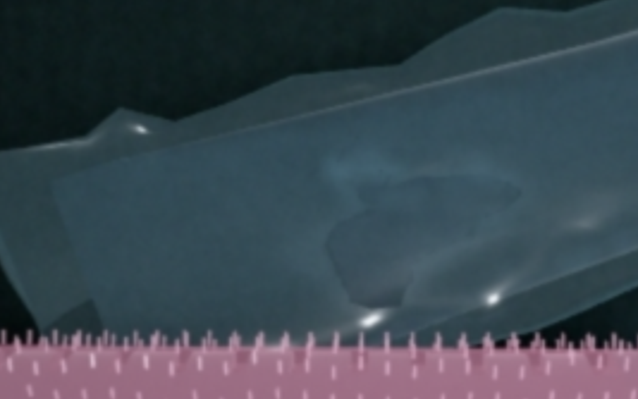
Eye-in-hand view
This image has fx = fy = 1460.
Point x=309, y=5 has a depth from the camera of 6.2 inches.
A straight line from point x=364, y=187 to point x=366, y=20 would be 0.8 inches long.
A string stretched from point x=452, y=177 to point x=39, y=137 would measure 1.9 inches.
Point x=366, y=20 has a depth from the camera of 6.2 inches.
